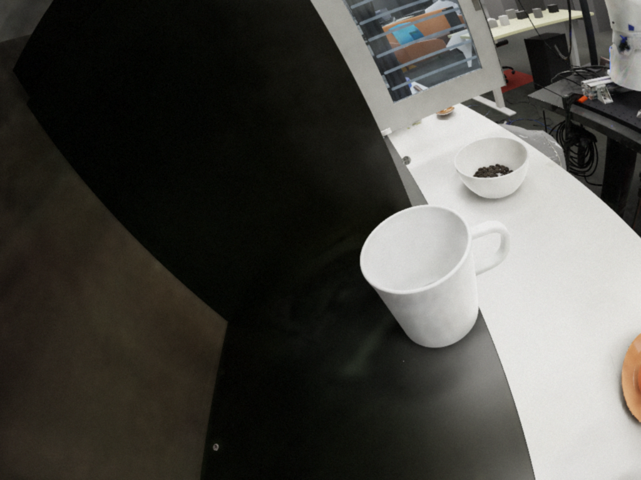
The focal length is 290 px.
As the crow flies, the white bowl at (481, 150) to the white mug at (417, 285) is 30.7 cm.
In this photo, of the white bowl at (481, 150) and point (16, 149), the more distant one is the white bowl at (481, 150).
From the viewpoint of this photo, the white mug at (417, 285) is 23.7 cm away.
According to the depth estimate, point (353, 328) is 25.1 cm from the camera.
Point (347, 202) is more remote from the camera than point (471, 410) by 10.9 cm.
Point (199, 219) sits 25.5 cm from the camera.
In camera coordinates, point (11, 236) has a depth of 13.1 cm.
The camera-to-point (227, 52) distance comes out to 17.4 cm.
